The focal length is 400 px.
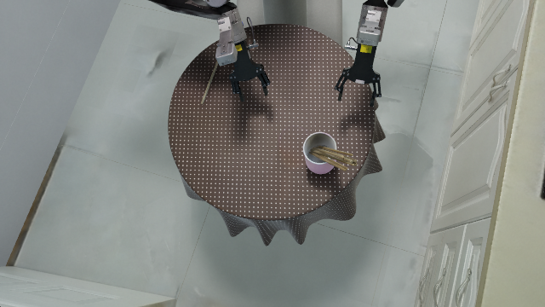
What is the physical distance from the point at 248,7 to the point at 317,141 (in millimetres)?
993

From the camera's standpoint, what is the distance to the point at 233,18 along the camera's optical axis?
95.0cm

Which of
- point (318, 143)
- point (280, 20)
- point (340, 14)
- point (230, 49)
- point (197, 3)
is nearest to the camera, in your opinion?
point (230, 49)

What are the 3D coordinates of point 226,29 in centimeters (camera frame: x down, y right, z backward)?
(-28.3, -10.4, -92.5)

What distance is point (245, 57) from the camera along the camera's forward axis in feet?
3.290

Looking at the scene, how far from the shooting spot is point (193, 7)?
0.937 m

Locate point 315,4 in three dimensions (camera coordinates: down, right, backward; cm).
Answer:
(-64.9, 18.8, -177.0)

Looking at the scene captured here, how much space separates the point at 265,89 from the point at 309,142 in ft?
0.588

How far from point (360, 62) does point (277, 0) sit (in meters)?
0.712

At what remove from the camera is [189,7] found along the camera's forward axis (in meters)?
0.938

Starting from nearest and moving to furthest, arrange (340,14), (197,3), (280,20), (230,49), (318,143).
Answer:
(230,49)
(197,3)
(318,143)
(280,20)
(340,14)

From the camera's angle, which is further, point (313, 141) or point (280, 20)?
point (280, 20)

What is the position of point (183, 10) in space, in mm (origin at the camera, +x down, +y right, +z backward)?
(-334, -208, -947)

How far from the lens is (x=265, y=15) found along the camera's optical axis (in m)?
1.603

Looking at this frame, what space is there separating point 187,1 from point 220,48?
6.13 inches

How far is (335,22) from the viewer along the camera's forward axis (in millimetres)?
1735

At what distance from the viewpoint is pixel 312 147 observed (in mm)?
1098

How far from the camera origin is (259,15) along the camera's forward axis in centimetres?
179.2

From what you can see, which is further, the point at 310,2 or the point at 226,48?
the point at 310,2

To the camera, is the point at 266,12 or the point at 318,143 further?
the point at 266,12

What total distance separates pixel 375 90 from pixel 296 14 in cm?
73.2

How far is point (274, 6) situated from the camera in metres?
1.539

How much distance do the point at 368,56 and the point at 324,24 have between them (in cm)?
87.5
